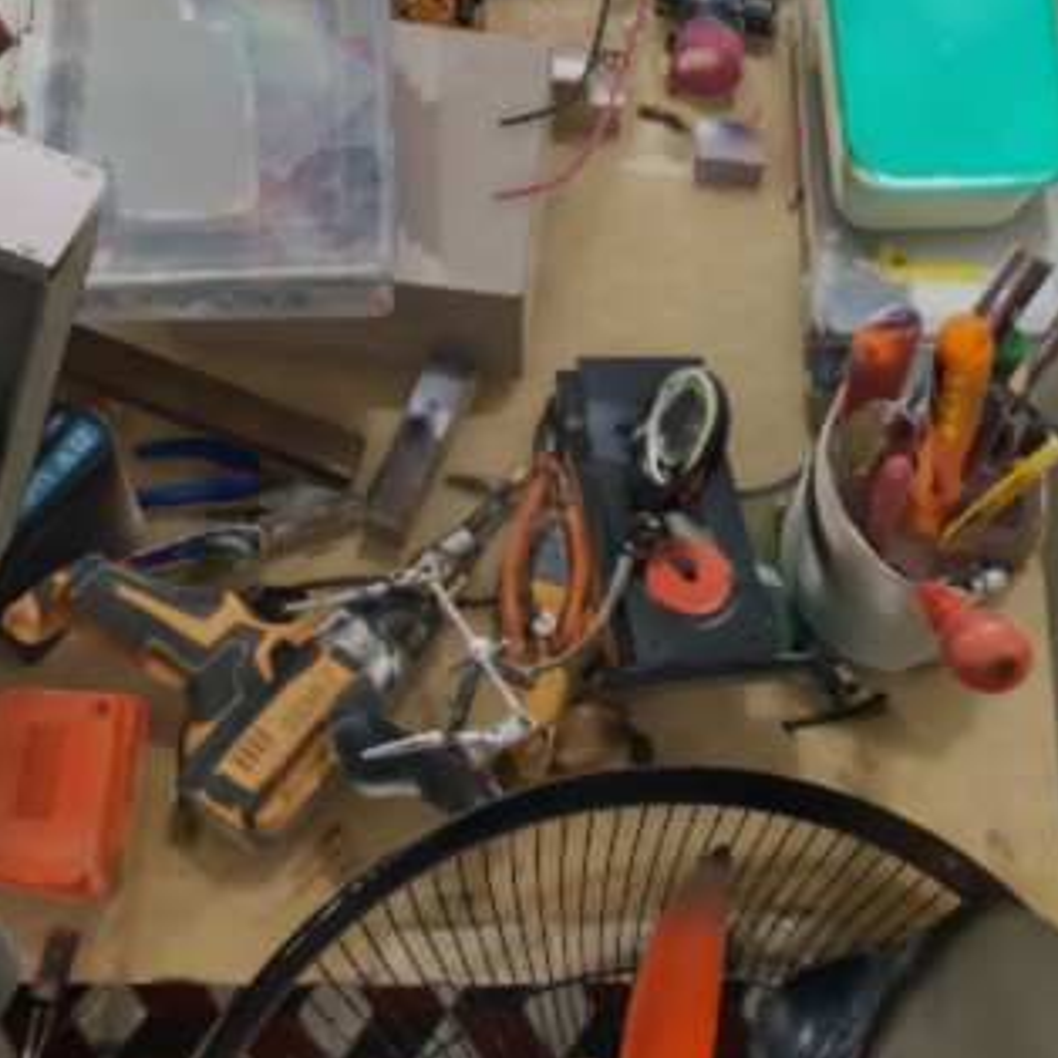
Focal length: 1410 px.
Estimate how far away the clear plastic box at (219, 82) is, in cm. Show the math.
True span ~ 17.0 cm
Endpoints: (21, 82), (393, 82)
Span in pixels = 393 - 21 = 372 px
Distance = focal length * true span / span in pixels = 1410 * 17.0 / 372 = 64.4 cm
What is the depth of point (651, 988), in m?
0.631
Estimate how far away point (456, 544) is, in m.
0.719
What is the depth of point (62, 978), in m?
0.641
